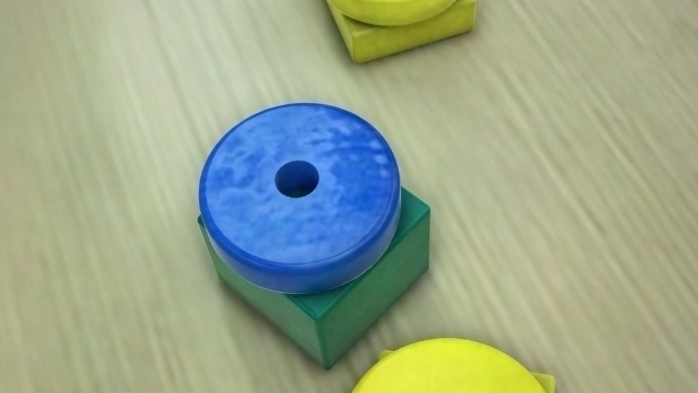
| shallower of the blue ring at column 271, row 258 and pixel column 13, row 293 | The blue ring at column 271, row 258. |
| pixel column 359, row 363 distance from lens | 0.194 m. |
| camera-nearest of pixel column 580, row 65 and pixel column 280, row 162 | Pixel column 280, row 162. |
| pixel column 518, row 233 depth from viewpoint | 0.208 m. |
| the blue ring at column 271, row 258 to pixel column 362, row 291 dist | 0.021 m. |
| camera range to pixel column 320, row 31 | 0.243 m. |
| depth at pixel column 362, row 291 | 0.181 m. |
